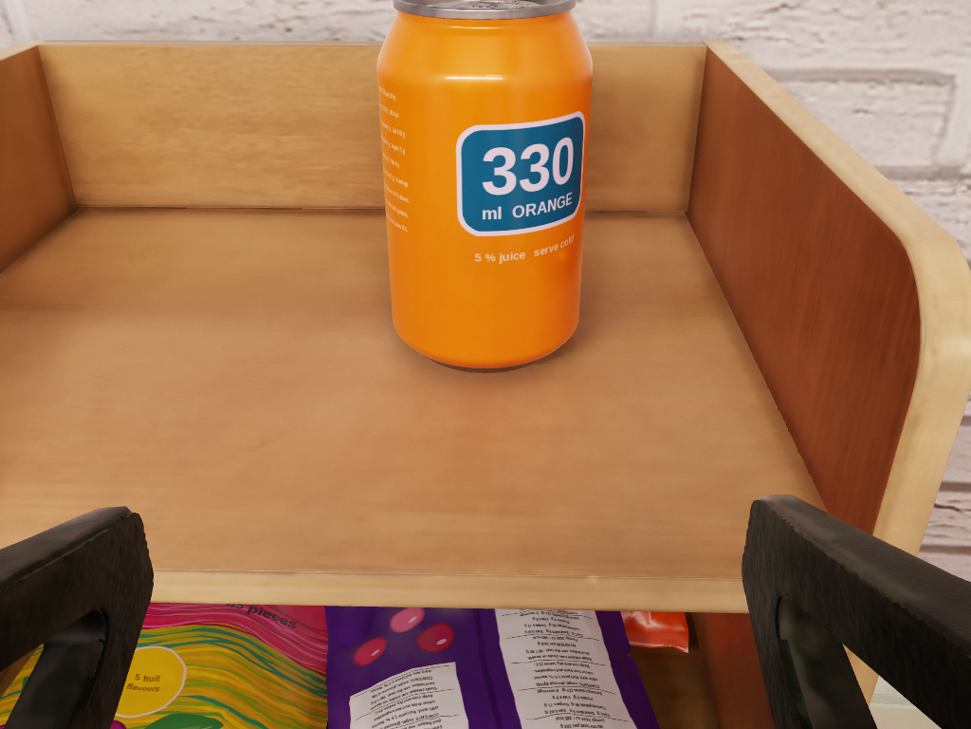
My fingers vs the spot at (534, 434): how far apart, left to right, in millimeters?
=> right by 20
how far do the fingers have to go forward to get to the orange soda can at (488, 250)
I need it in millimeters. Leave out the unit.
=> 163
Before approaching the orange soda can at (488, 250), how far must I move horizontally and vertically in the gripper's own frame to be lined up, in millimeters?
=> right by 6, then down by 15
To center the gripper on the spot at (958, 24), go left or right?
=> right
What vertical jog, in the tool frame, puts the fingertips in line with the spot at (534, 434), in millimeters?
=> down by 65
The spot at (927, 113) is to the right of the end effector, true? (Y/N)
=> Y
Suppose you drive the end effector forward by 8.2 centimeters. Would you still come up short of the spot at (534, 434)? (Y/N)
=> Y
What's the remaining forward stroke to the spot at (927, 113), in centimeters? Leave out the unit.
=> 32.9
